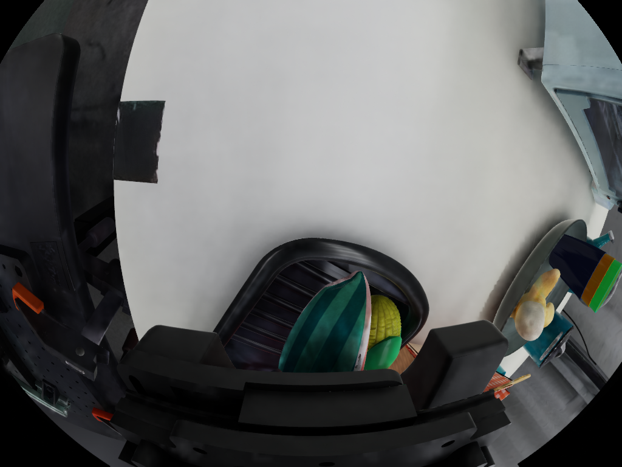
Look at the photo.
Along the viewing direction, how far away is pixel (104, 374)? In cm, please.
16.3

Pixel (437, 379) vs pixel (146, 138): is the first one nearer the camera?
yes

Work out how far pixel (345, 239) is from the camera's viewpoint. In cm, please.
16.7

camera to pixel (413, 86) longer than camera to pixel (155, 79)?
yes

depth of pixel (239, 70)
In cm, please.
11.0

